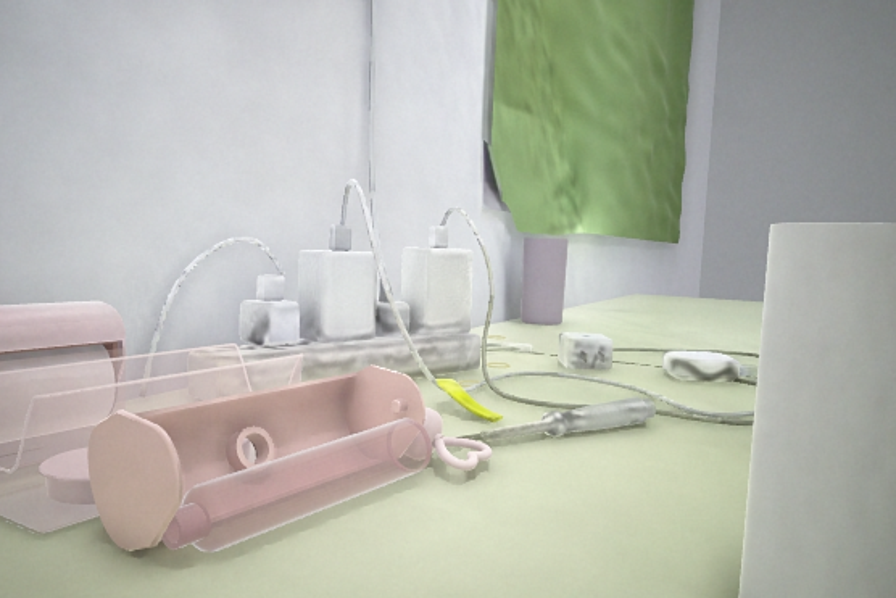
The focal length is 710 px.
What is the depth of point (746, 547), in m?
0.176
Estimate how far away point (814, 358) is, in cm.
15.5
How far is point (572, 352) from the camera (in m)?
0.549
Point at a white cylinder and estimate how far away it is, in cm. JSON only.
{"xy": [885, 358], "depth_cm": 14.8}
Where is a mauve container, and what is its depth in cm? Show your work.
Location: (550, 308)
Endpoints: (522, 280), (565, 282)
Span in the image = √((565 − 522)² + (282 − 280)²) = 43 px
Real span ≈ 5.2 cm
Distance = focal length × real span / span in the image = 710 × 5.2 / 43 = 85.9 cm
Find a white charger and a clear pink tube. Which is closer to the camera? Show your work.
White charger: at (352, 302), depth ≈ 45.7 cm
Clear pink tube: at (265, 505), depth ≈ 21.2 cm
Compare the depths: 21.2 < 45.7
Closer: clear pink tube
